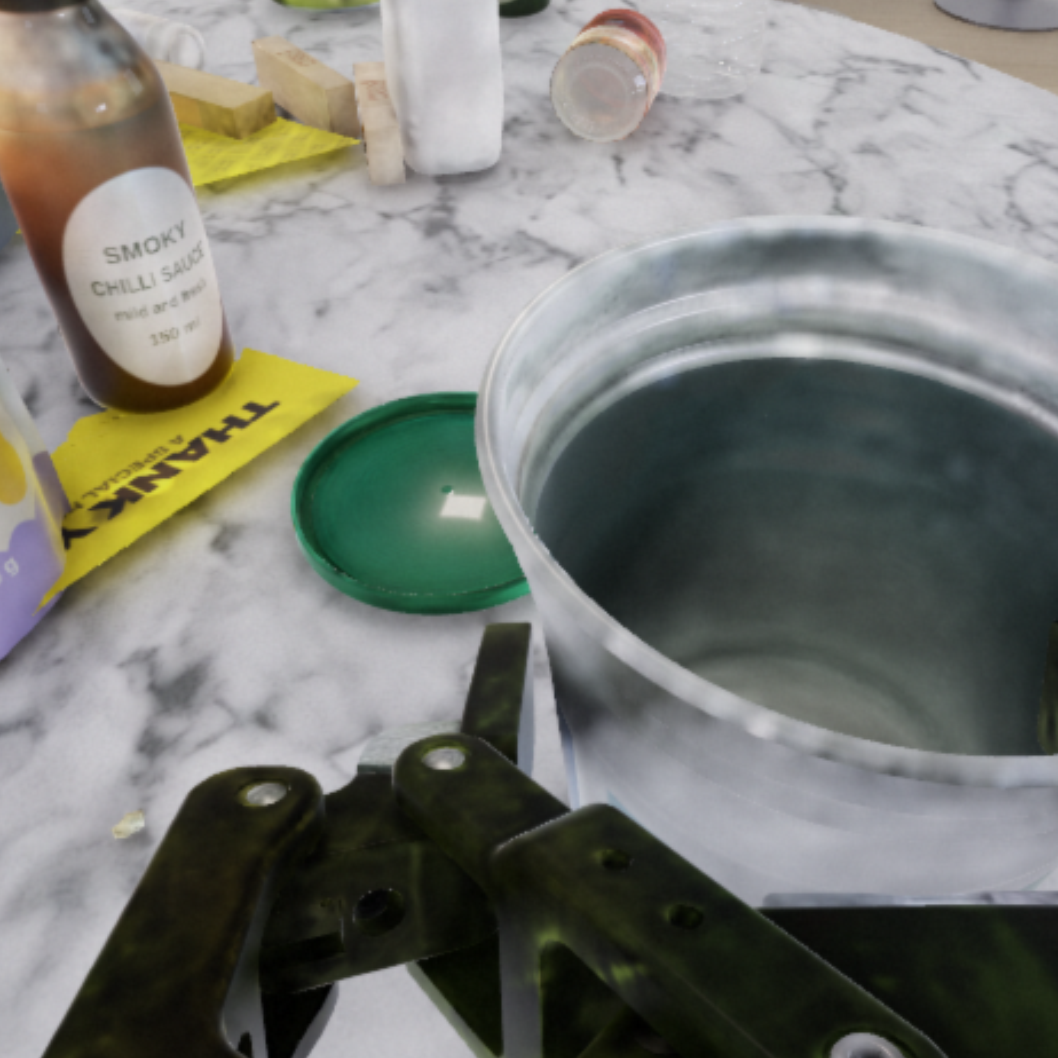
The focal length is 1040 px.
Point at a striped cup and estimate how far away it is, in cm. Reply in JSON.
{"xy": [834, 557], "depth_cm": 19.5}
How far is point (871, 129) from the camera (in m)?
0.50
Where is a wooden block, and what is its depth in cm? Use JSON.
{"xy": [333, 90], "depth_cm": 46.1}
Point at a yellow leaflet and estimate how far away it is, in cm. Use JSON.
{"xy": [177, 461], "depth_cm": 30.7}
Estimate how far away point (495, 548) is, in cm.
28.4
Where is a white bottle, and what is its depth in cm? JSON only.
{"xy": [433, 17], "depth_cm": 39.9}
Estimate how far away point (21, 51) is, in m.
0.26
